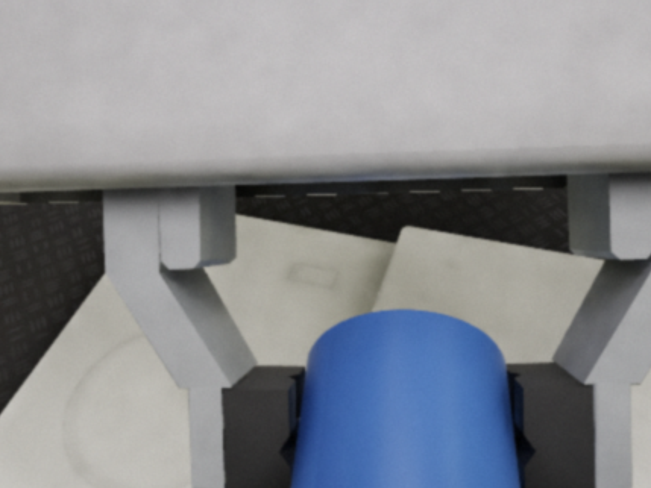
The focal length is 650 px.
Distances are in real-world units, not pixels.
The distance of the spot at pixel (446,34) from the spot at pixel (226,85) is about 28 mm.
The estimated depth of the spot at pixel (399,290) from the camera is 225 mm.
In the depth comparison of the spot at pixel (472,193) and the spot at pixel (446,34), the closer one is the spot at pixel (446,34).
